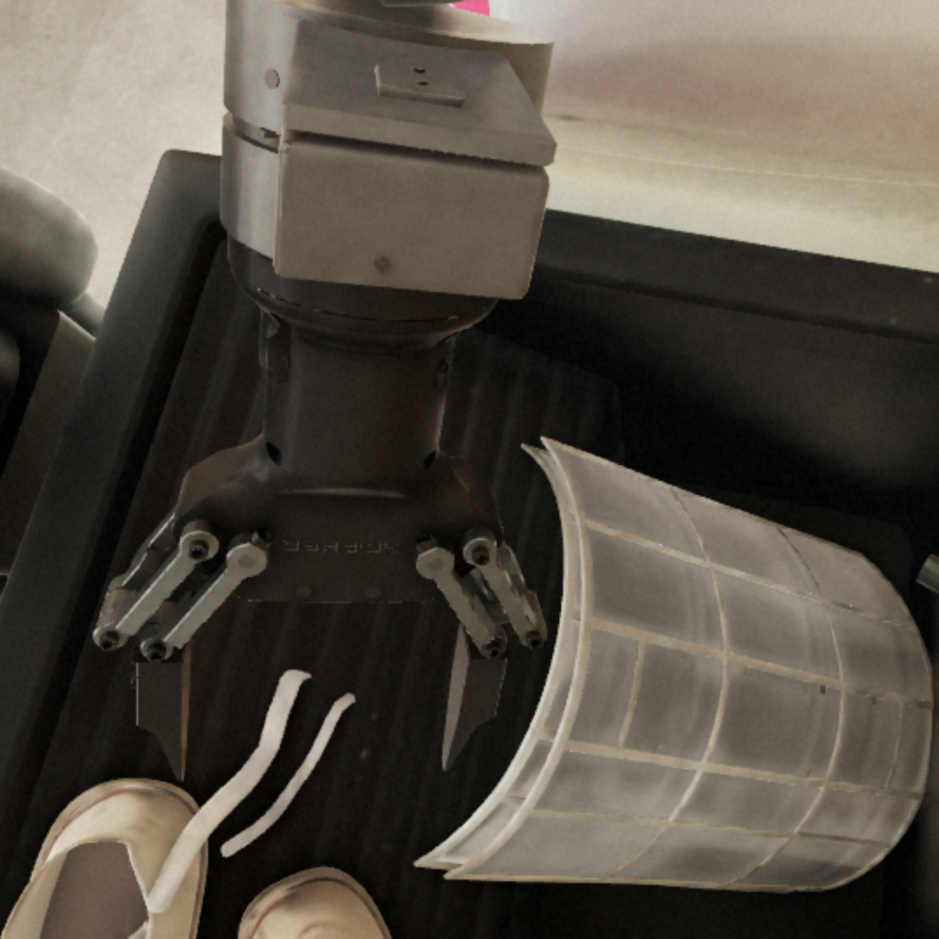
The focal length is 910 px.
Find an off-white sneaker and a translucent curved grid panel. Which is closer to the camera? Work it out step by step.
Off-white sneaker: at (130, 887), depth ≈ 41.4 cm
Translucent curved grid panel: at (756, 646), depth ≈ 50.1 cm
Comparison: 41.4 < 50.1
Answer: off-white sneaker
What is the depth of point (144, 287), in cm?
46.3
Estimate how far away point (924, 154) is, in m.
0.41
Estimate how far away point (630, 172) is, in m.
0.47
